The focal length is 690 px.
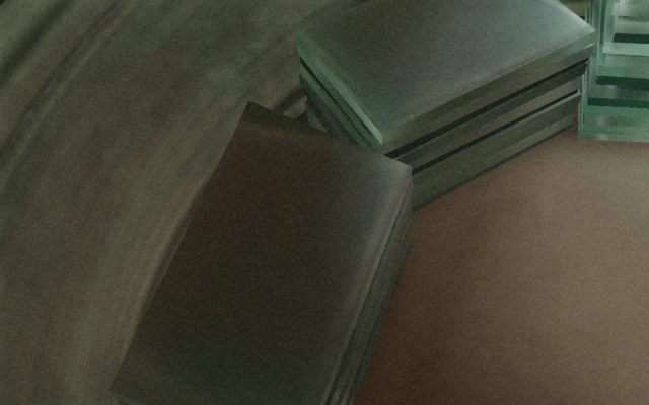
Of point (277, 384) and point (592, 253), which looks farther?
point (592, 253)

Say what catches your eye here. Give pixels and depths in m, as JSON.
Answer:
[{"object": "packed green square", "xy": [633, 111], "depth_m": 0.162}]

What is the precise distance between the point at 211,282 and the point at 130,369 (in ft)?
0.065

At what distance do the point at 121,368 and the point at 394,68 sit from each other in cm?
8.3

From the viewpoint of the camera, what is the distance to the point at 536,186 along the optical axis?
0.163 meters

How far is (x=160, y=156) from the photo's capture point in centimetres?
13.9

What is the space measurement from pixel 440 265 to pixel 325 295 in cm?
4.2

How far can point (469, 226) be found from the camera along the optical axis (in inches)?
6.21

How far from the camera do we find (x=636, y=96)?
0.157 meters

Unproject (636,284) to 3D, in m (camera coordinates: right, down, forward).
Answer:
(0.065, 0.017, 0.144)

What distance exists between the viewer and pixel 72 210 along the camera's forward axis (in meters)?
0.112

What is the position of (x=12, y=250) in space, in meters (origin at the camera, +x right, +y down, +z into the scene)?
(-0.043, 0.007, 0.096)

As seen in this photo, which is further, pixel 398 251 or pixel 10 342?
pixel 398 251

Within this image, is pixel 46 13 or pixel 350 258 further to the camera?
pixel 350 258

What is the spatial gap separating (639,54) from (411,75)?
0.050 m

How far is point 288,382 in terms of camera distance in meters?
0.108

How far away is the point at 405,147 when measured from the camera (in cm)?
14.5

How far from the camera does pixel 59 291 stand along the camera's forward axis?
0.353 feet
